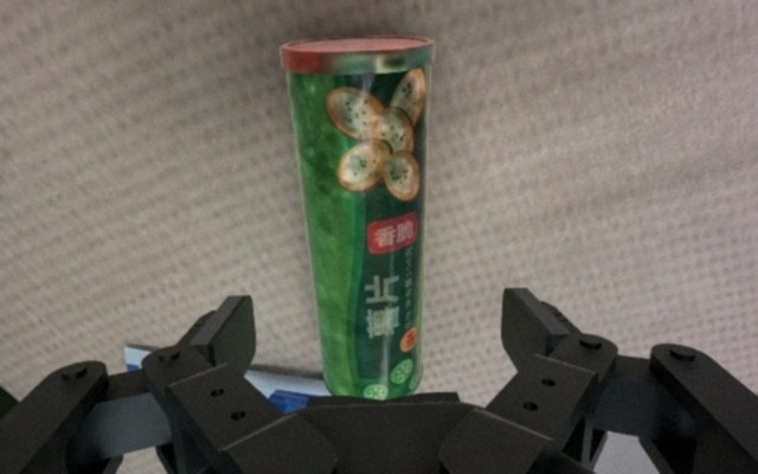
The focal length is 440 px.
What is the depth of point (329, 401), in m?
0.09
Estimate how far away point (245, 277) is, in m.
0.30
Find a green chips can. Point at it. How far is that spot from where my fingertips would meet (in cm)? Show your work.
Where the fingertips would meet: pixel (378, 310), depth ≈ 15.7 cm
Green chips can: pixel (347, 119), depth ≈ 18.6 cm
Ahead = object depth - fingertip depth = 18.6 - 15.7 = 2.9 cm
Right of the fingertips ≈ -1.3 cm
Down from the fingertips ≈ -7.6 cm
Distance = √(ahead² + right² + down²) = √(2.9² + (-1.3)² + (-7.6)²) = 8.2 cm
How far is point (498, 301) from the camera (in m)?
0.32
